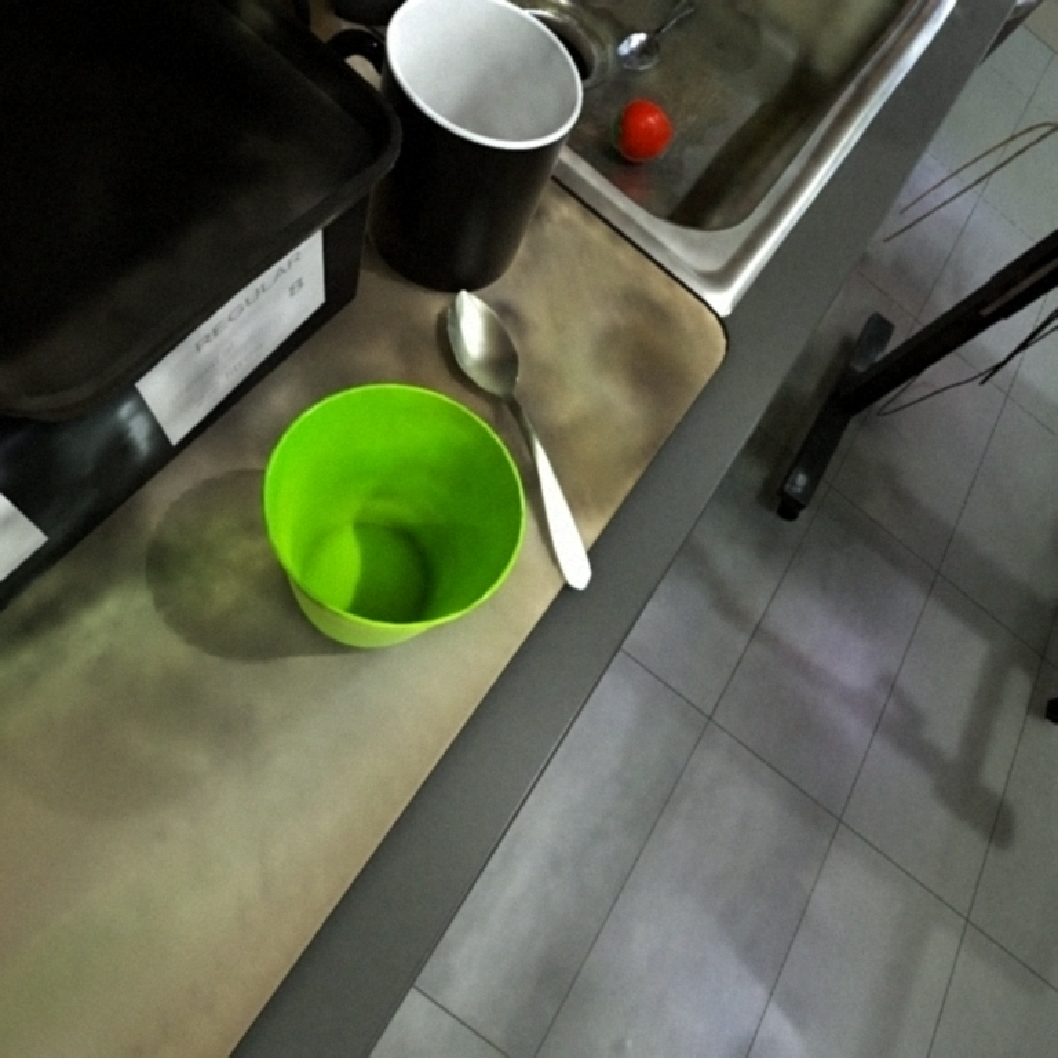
What's the z-distance of the green cup at x=391, y=514 from the camera?
[1] 49cm
[2] 32cm

[2]

How wide is the green cup at x=391, y=514 from the gripper's point of view?
[1] 4cm
[2] 2cm
[3] 1cm
[4] 8cm

[4]

